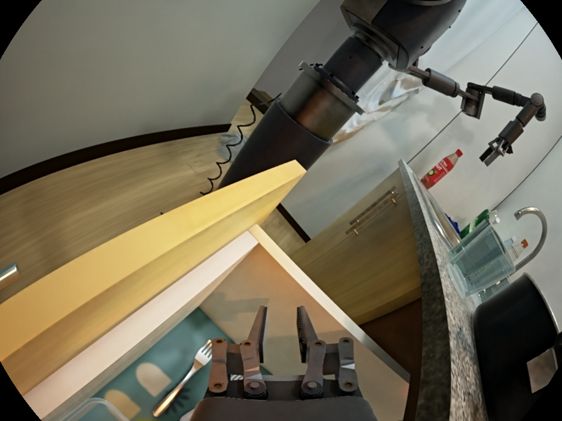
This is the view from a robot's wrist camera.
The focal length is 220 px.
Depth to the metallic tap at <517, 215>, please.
15.0 inches
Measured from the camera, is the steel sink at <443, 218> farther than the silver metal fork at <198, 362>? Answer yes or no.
Yes
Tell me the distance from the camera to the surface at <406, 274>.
10.3 inches
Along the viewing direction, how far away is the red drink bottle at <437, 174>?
29.5 inches
